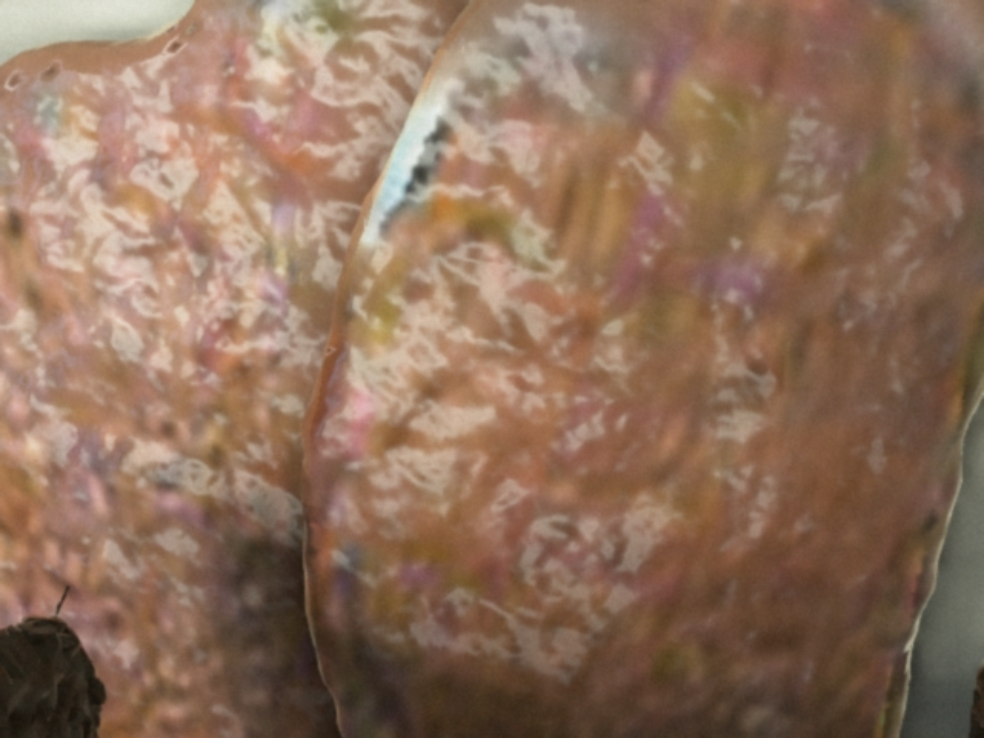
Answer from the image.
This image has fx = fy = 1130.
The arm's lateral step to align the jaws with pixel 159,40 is 4cm to the left.
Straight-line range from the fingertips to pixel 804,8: 6cm.
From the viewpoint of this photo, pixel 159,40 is 11cm away.
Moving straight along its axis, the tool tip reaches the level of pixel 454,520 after 1cm.
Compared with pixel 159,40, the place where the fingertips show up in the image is lower.
